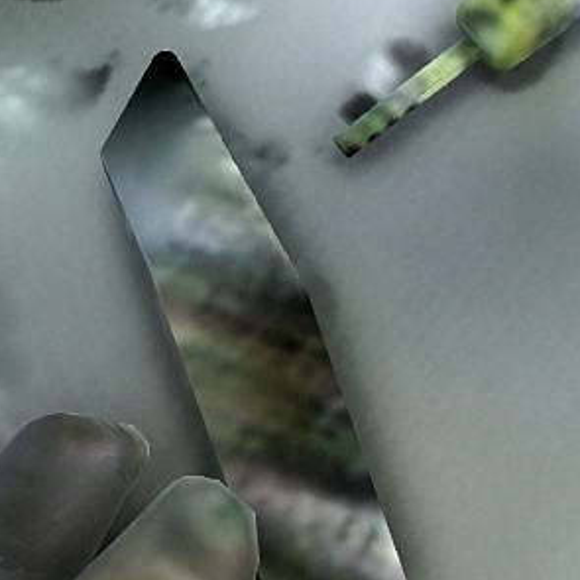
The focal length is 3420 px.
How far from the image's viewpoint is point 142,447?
682mm

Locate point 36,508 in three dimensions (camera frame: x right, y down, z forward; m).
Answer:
(-0.049, 0.042, 0.667)

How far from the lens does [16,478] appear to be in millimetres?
670

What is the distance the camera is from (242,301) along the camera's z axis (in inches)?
27.99

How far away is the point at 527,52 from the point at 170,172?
0.080m

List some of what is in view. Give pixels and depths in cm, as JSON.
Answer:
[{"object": "flat angular bar", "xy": [197, 236], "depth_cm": 71.9}, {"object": "screwdriver", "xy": [494, 18], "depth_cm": 72.1}]

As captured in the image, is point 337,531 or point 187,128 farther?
point 187,128

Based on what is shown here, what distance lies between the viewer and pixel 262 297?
27.97 inches

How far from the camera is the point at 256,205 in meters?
0.720

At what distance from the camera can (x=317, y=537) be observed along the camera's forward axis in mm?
685

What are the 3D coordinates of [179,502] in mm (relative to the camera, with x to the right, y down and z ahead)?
(-21, 41, 660)

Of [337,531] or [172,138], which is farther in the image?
[172,138]

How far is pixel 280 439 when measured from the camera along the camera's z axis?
2.283ft

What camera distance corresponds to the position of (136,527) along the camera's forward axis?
0.665m

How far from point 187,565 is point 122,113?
0.132 meters
